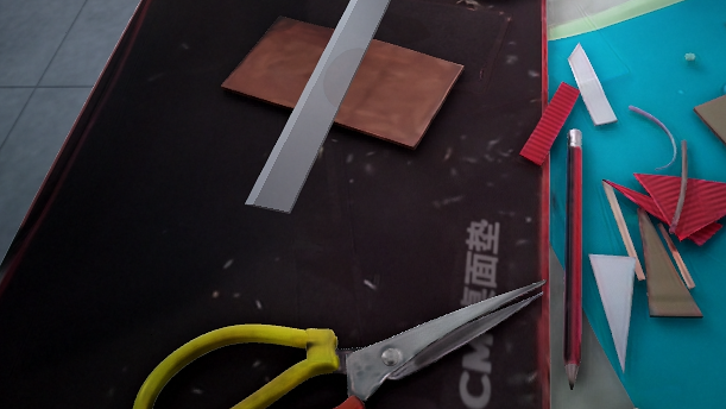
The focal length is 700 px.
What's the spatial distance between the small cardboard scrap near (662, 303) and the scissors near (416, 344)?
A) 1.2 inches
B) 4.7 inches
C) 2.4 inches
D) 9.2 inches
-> B
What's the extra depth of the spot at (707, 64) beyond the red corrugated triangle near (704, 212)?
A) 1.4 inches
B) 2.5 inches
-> B
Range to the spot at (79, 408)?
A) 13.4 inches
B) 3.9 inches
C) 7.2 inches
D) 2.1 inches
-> A
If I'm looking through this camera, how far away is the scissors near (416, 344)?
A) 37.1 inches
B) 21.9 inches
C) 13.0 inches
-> C
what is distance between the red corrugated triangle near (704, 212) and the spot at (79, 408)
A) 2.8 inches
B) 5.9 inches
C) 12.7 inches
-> C
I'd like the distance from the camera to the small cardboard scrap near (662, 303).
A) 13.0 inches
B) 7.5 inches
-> A
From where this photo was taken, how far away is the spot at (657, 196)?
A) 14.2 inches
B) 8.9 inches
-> A
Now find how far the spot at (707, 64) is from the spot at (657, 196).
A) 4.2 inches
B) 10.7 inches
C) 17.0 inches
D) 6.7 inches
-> A
